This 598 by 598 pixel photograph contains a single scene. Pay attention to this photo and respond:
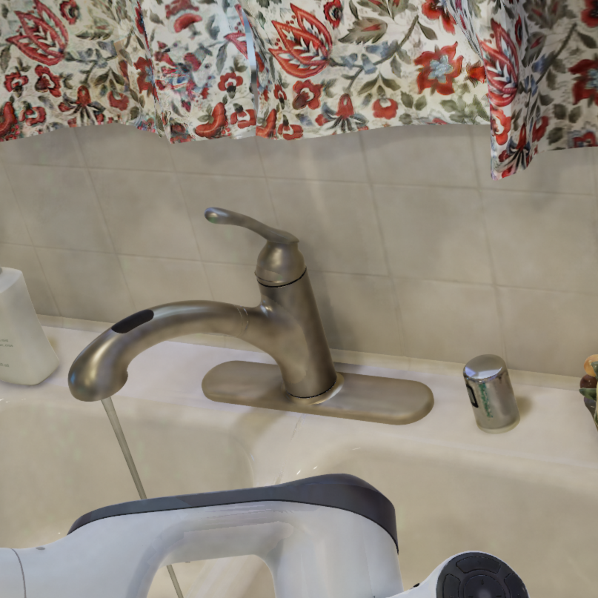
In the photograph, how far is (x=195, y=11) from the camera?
1.290 m

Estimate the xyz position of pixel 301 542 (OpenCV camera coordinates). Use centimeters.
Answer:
(0.2, 17.9, 105.6)

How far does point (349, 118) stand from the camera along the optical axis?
50.38 inches

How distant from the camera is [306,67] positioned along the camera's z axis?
125.8 centimetres

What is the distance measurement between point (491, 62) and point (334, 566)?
401 mm

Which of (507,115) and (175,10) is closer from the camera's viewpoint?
(507,115)

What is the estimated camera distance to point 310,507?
3.489ft

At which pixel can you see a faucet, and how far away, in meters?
[301,356], 1.456 meters

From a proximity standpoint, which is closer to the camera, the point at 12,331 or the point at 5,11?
the point at 5,11

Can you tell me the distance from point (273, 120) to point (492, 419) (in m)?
0.361

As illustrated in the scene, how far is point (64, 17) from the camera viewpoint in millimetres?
1381

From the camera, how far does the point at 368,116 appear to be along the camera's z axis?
1.280 metres

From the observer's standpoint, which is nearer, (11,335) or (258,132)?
(258,132)

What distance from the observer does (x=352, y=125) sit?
4.206 ft

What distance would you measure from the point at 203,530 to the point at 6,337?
0.648 meters

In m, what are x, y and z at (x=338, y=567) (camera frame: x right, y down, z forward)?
(0.028, 0.194, 1.041)

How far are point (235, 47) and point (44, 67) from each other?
21.2cm

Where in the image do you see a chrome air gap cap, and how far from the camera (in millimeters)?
(483,388), 1378 millimeters

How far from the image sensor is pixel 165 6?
127.8 centimetres
